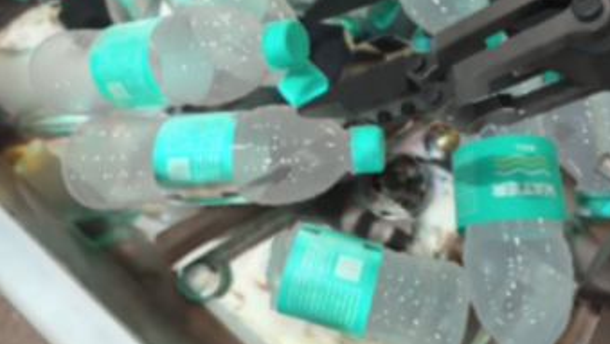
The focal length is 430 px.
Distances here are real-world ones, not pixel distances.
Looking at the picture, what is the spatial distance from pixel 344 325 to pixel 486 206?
113 millimetres

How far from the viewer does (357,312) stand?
10.66 inches

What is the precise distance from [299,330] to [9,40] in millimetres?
357

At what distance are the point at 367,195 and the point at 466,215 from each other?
8.6 cm

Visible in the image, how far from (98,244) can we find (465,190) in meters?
0.27

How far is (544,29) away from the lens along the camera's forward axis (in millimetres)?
90

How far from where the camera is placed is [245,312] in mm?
330

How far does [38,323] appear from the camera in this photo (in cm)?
25.8

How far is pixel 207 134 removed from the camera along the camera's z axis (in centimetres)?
28.2

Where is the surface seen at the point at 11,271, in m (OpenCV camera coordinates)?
(-0.149, 0.048, 0.268)

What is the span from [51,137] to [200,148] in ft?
0.56

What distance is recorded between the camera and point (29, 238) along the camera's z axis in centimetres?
27.2

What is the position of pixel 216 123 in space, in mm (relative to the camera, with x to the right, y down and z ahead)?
(-51, -34, 286)

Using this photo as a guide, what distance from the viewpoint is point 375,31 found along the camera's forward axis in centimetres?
39.2

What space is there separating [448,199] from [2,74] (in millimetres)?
393

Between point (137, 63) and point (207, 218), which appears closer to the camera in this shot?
point (137, 63)

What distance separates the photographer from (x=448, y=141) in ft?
1.05

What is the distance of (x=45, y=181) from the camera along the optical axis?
0.37m

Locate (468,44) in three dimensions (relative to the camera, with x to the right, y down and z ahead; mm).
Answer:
(47, -36, 109)
